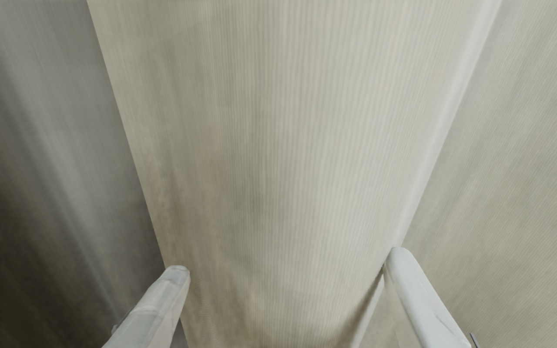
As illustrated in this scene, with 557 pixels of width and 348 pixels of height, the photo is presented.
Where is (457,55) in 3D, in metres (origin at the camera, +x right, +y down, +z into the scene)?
(0.039, -0.026, 0.065)

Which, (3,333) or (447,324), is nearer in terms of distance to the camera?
(447,324)

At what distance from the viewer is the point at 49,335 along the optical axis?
13.27 inches

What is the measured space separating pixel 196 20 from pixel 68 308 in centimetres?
41.6

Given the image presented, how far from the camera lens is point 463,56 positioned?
71 mm

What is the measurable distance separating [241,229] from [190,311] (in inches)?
7.74

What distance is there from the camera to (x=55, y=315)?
348 millimetres

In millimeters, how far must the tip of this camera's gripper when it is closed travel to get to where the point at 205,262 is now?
61

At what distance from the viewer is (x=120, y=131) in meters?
0.24

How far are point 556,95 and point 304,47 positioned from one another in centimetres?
17.9

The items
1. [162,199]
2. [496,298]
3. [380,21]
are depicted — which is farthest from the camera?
[496,298]

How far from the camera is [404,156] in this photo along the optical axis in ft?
0.23

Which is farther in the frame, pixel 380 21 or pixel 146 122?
pixel 146 122

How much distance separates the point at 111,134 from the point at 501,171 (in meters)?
0.28

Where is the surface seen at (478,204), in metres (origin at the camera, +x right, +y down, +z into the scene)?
(0.140, 0.021, 0.205)

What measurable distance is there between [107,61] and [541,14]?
0.722 feet

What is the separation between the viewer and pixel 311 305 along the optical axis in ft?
0.31

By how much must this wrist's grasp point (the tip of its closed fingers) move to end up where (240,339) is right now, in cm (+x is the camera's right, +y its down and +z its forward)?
(-2.1, 4.1, 3.0)

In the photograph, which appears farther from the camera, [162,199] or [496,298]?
[496,298]

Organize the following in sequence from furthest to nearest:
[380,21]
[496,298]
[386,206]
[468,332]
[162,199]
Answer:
[468,332] → [496,298] → [162,199] → [386,206] → [380,21]

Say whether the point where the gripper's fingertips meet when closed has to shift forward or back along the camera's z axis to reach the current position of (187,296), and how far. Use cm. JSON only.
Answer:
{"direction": "forward", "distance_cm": 13.0}

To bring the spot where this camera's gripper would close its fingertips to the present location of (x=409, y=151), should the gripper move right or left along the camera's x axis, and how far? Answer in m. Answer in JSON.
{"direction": "right", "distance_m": 0.028}

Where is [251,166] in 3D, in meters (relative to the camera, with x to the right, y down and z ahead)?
(-0.007, -0.002, 0.078)

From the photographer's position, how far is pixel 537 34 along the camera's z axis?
151mm

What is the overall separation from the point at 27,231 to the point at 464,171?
387mm

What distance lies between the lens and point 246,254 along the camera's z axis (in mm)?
100

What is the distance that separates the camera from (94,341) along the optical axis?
15.70 inches
